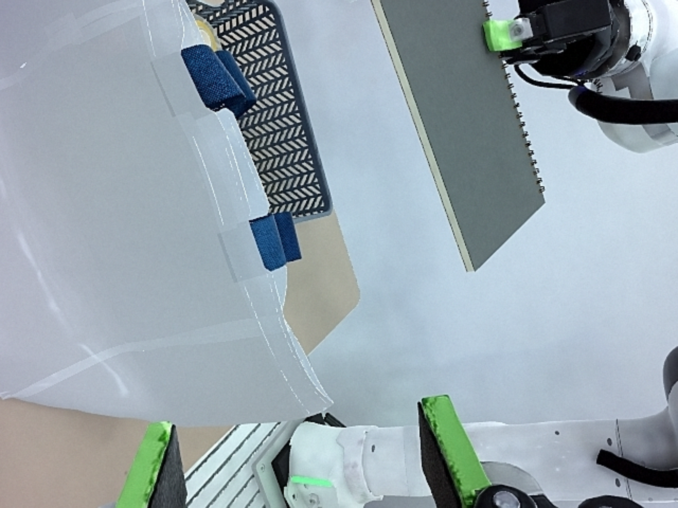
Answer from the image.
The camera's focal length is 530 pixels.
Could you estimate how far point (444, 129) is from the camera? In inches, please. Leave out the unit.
14.9
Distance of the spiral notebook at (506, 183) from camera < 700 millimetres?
yes
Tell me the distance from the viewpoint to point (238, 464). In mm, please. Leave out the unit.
849
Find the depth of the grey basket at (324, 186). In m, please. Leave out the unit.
0.721
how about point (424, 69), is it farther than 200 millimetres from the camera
yes
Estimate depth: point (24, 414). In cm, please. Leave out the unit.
43.6
